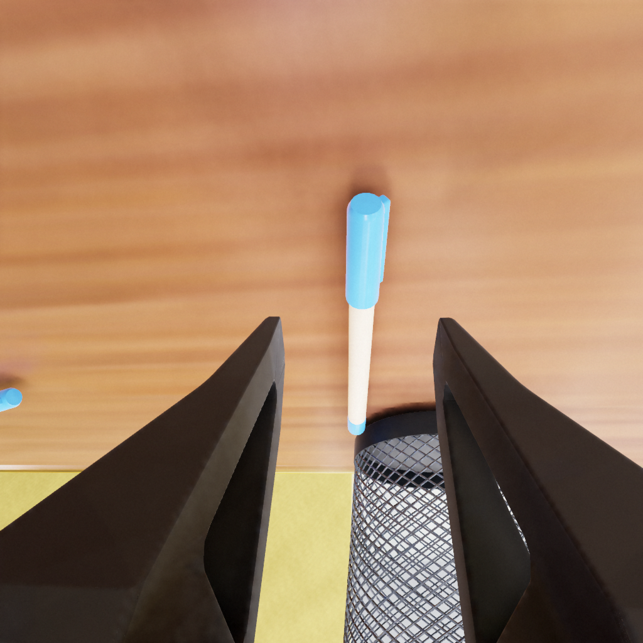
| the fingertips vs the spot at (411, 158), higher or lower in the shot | Lower |
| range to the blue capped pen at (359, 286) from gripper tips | 0.025 metres |
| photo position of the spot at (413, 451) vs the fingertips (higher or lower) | Lower |
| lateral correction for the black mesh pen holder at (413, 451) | Right |
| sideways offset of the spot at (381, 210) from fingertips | Right 0.005 metres |
